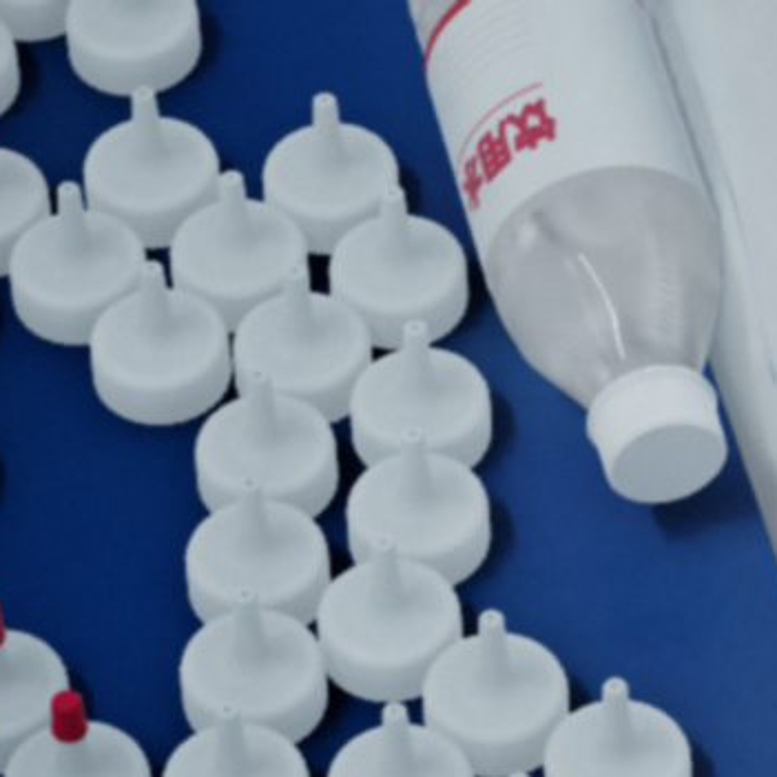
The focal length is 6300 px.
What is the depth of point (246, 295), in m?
1.510
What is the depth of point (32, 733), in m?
1.424
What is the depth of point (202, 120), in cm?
156.7
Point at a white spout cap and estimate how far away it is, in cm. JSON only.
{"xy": [237, 775], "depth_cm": 140.5}
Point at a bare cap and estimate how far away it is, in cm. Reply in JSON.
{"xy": [384, 277], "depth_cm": 151.0}
